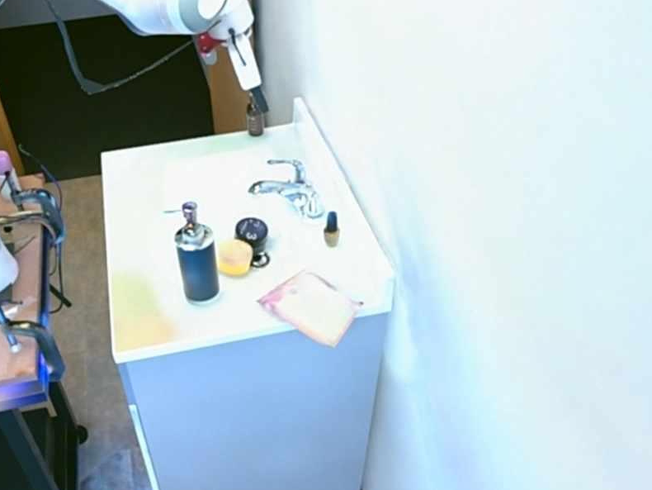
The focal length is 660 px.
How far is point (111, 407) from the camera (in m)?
2.05
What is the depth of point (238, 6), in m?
1.18
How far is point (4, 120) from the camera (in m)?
2.81
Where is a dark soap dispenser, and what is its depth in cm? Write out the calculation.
Pixel: (196, 269)
Opposite edges: (179, 268), (217, 263)
Span in the image = sqrt((217 - 179)**2 + (268 - 263)**2) = 38 px
Actual span ~ 6.3 cm
Depth = focal length * actual span / span in the image = 660 * 6.3 / 38 = 109.4 cm
